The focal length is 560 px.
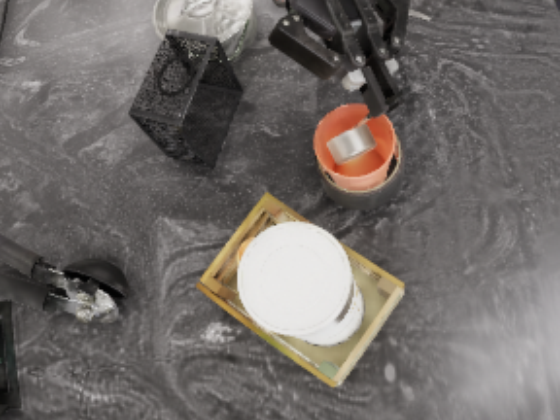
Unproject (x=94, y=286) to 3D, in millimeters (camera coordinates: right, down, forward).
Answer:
(-195, 83, 566)

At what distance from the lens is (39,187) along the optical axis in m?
0.653

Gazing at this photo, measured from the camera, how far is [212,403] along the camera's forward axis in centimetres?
54.3

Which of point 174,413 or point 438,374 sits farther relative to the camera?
point 174,413

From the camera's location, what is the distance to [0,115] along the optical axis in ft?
2.295

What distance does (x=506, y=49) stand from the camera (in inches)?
23.21

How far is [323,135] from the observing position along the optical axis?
534mm

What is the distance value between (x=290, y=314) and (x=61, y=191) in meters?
0.394

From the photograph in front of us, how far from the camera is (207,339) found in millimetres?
563

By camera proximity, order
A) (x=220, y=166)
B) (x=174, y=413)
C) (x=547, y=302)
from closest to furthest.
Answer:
(x=547, y=302) → (x=174, y=413) → (x=220, y=166)

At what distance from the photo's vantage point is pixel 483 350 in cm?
50.5

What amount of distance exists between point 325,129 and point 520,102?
8.95 inches

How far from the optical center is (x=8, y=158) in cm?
67.6

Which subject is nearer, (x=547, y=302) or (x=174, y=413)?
(x=547, y=302)

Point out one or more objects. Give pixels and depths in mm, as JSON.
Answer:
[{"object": "silver measuring cup", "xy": [347, 144], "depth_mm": 493}, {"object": "black open frame box", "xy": [137, 117], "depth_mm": 529}]

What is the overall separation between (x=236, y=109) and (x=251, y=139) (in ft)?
0.137

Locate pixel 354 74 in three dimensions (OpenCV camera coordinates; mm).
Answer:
(57, -105, 421)

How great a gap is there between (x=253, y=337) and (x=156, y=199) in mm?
187
